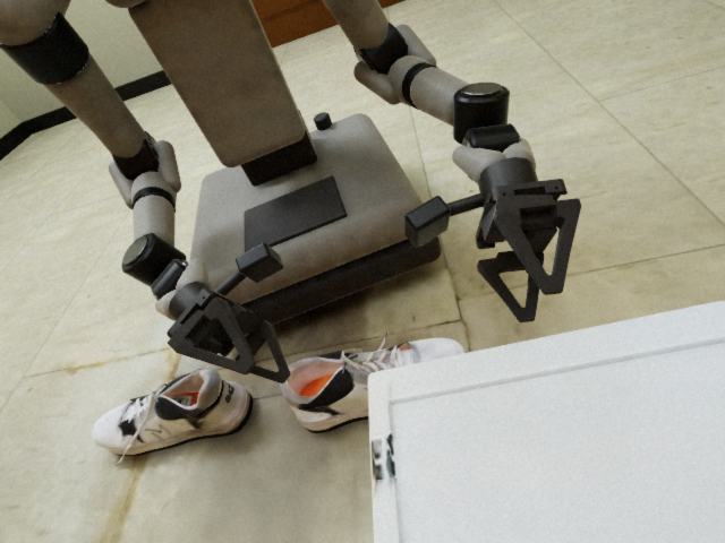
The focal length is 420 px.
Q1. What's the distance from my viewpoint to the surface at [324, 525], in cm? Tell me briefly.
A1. 58.2cm.

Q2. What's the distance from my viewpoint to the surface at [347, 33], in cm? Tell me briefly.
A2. 65.3cm.

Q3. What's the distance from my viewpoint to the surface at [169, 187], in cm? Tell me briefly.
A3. 71.1cm.

